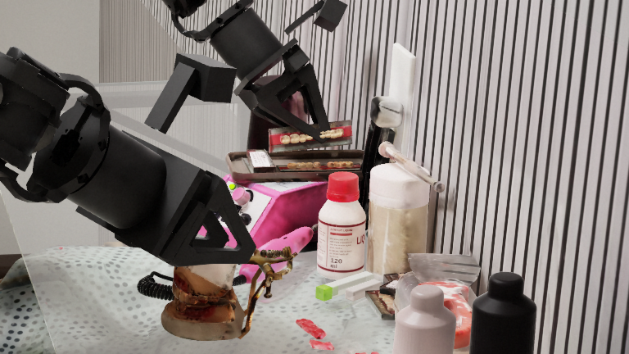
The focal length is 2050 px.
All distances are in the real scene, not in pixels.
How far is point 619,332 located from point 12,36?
2592 mm

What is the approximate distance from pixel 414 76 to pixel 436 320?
55.2cm

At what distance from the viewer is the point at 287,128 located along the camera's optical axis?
210.2 centimetres

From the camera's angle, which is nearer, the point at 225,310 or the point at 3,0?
the point at 225,310

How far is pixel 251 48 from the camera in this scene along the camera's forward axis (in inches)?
81.86

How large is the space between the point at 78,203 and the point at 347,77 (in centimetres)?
92.8

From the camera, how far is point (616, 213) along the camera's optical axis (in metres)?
1.538

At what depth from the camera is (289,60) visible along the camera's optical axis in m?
2.066

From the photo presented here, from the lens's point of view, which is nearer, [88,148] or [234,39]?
[88,148]

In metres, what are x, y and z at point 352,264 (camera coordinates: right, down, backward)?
(0.036, 0.083, -1.959)

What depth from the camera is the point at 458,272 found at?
1.815 metres

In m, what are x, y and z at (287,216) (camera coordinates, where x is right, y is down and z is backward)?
(-0.027, 0.040, -2.043)

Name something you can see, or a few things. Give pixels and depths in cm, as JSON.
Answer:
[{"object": "dental model", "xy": [203, 297], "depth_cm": 179.9}, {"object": "white bottle", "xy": [341, 258], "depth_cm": 195.4}, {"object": "black bottle", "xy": [506, 314], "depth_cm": 148.2}, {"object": "tooth card", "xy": [288, 134], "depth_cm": 210.0}]

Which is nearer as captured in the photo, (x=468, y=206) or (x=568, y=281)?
(x=568, y=281)

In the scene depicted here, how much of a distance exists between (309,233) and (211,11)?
977 mm

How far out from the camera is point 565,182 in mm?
1636

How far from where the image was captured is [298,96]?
7.239ft

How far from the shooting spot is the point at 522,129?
1728mm
